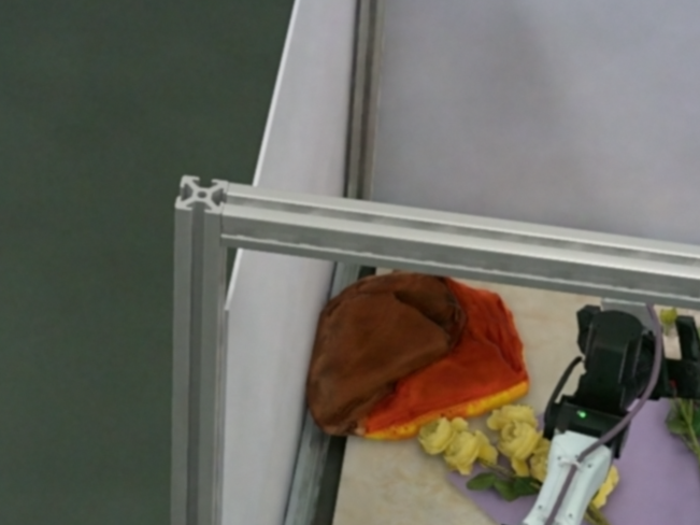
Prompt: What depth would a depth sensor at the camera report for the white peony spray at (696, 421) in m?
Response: 3.89m

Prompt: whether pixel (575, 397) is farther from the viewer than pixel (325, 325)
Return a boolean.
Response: false

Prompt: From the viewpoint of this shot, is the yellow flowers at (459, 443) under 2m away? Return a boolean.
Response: false

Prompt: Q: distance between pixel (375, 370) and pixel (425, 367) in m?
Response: 0.07m

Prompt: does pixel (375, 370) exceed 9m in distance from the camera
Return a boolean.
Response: false

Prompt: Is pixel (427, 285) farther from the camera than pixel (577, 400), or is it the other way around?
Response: pixel (427, 285)

